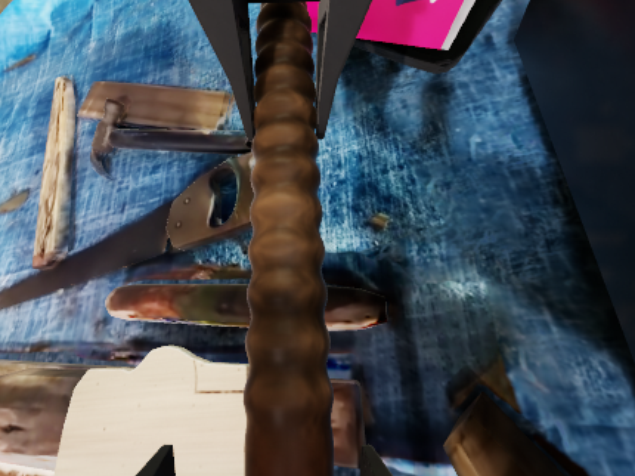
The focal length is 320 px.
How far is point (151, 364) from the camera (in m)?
0.302
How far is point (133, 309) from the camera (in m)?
0.354
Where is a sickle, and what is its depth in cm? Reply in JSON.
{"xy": [278, 303], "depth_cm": 12.0}
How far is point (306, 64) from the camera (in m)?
0.179
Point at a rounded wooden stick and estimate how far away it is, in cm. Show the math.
Position in the image: (194, 303)
Endpoints: (177, 284), (177, 323)
Size in pixels = 323 − 284 = 39 px
Physical size ≈ 4.0 cm
Distance from the camera = focal length × physical size / size in pixels = 320 × 4.0 / 39 = 32.8 cm
